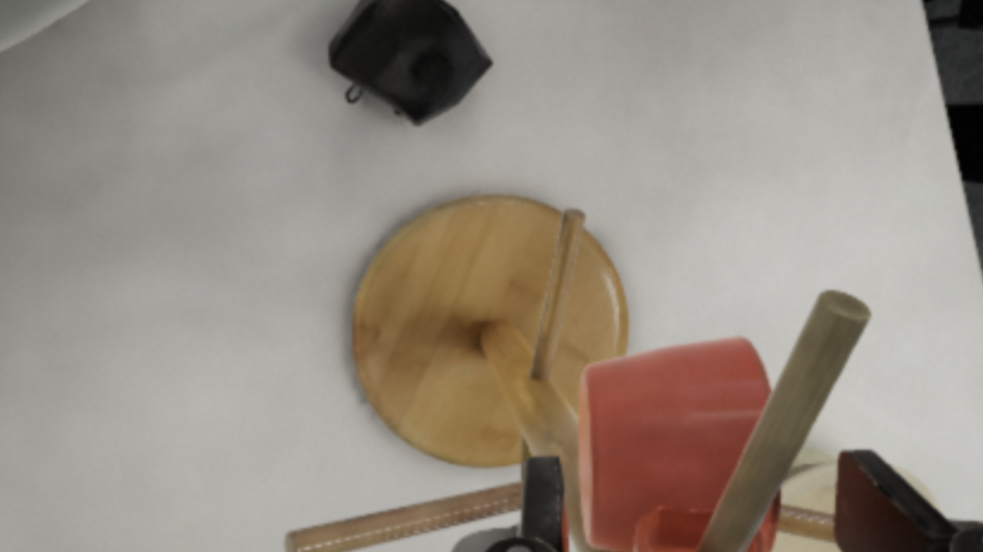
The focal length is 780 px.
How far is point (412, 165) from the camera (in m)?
0.437
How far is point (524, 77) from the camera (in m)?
0.438
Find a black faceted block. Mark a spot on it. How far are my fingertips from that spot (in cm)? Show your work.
Where the fingertips would meet: at (690, 485), depth ≈ 16.9 cm
Black faceted block: at (431, 58), depth ≈ 38.0 cm
Forward = object depth − fingertip depth = 38.0 − 16.9 = 21.1 cm
Right of the fingertips ≈ -8.6 cm
Down from the fingertips ≈ -16.2 cm
Total distance = √(forward² + right² + down²) = √(21.1² + (-8.6)² + (-16.2)²) = 28.0 cm
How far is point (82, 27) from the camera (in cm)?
39.1
